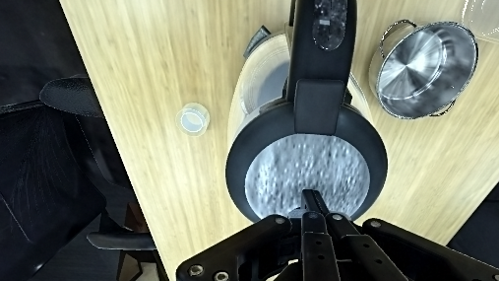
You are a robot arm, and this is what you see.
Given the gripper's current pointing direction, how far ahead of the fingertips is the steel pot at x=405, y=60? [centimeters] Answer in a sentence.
That'd be 22.4cm.
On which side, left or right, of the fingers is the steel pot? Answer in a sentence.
I'd say right.
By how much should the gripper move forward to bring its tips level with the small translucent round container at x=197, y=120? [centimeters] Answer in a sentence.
The small translucent round container is 26.4cm ahead.
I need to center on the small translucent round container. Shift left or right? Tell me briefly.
Left, that's it.
